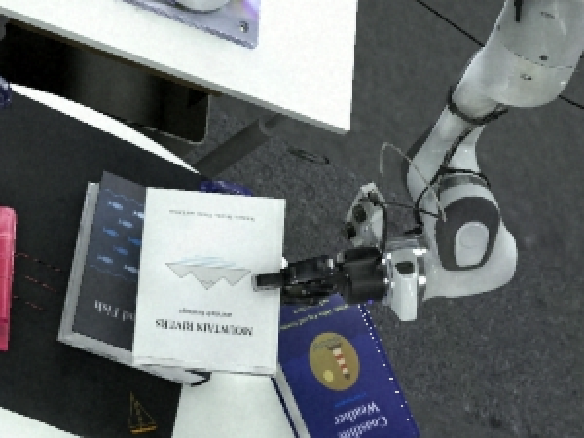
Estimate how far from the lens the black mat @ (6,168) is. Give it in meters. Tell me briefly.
Maybe 2.42 metres.

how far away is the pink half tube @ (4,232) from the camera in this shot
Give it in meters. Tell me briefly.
I'd estimate 2.36 metres.

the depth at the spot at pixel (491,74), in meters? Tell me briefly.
I'd estimate 2.23 metres.

